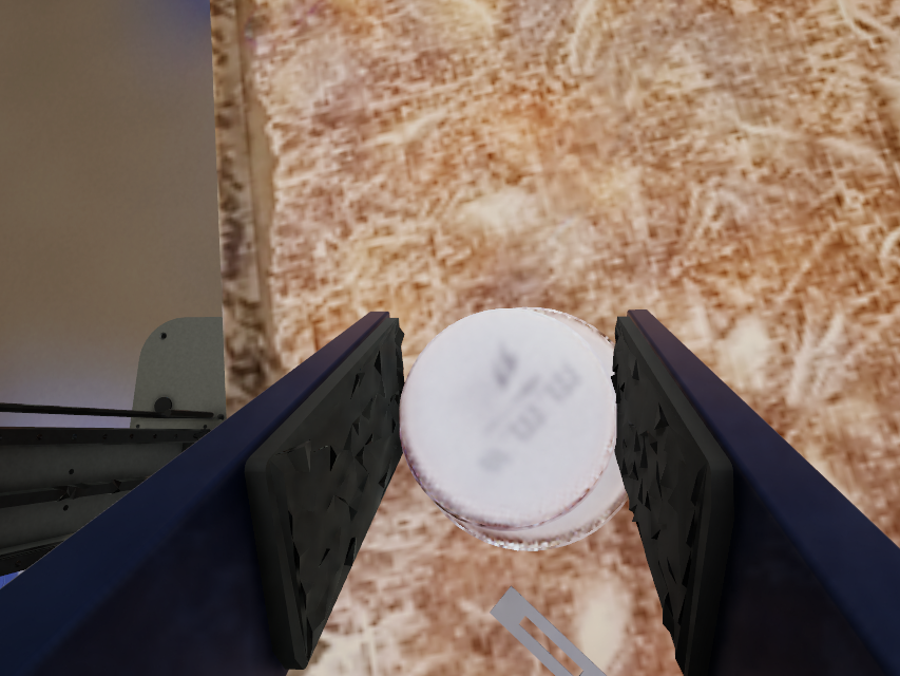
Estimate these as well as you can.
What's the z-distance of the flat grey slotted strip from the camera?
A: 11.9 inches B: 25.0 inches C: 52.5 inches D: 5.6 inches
D
